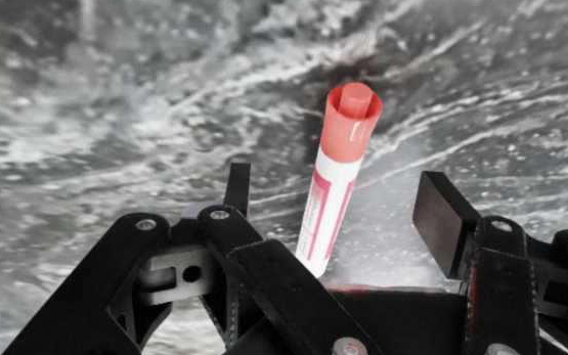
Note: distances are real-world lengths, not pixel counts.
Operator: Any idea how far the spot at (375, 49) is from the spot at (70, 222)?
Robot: 17.3 cm
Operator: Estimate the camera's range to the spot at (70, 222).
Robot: 23.2 cm
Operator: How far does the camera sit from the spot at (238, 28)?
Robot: 14.5 cm
